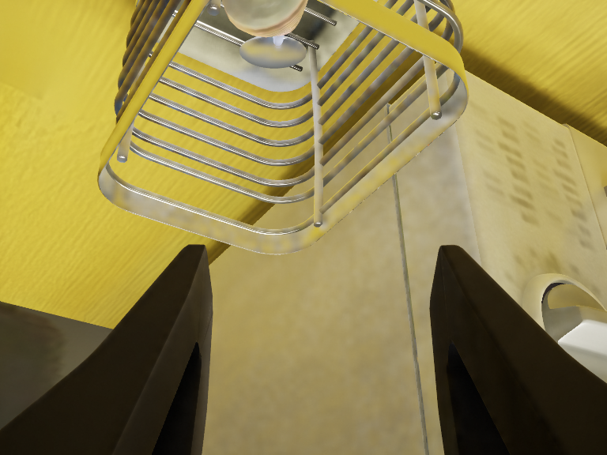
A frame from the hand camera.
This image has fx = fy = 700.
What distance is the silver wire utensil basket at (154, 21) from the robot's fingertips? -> 13.2 cm
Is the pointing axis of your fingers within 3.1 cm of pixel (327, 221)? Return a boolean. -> false
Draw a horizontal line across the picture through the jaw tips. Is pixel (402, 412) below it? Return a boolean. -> true
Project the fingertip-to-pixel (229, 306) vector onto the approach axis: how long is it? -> 17.1 cm
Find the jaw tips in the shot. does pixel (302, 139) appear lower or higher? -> higher
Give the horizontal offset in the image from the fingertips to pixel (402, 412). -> right: 3.0 cm
